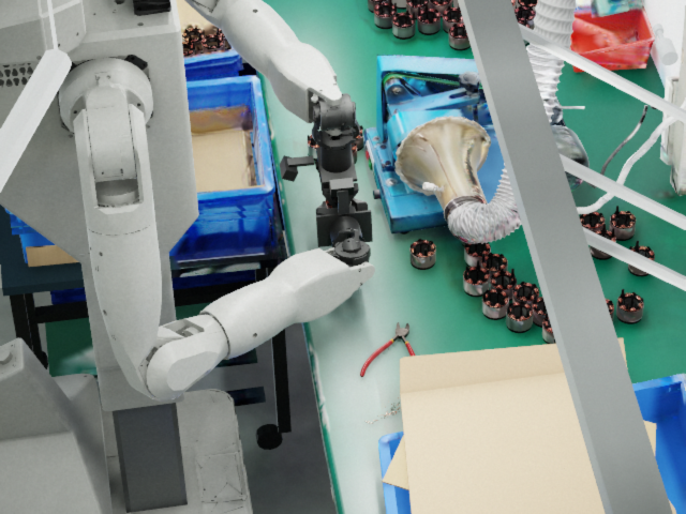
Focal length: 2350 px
> Is the spot at (177, 195) more in the foreground than the spot at (576, 24)?
[1] Yes [2] No
1
> Depth to the beige flared funnel at (428, 156), please.
[1] 4.38 m [2] 2.47 m [3] 7.79 m [4] 13.84 m
1
> between the stator at (516, 324) and the spot at (370, 25) which is further from camera
[1] the spot at (370, 25) [2] the stator at (516, 324)
1
> Give me the depth of the spot at (315, 224).
[1] 2.06 m [2] 4.52 m [3] 0.94 m
2
> What is the depth value of the spot at (436, 147)?
[1] 1.97 m [2] 2.93 m [3] 1.32 m [4] 4.38 m
4
> Quick sanity check: the spot at (563, 321) more than 1 m out from the camera?
[1] No [2] Yes
2
